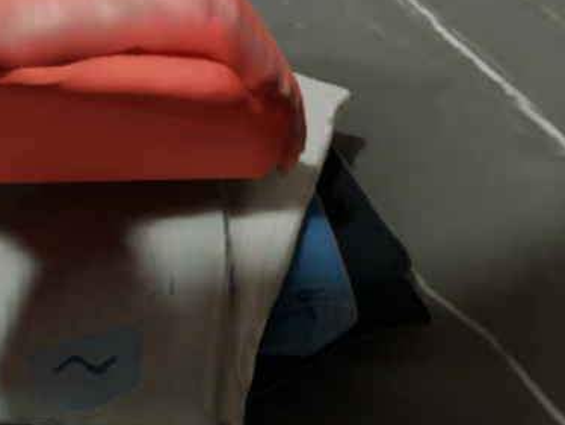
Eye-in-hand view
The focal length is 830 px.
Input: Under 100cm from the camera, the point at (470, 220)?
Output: Yes
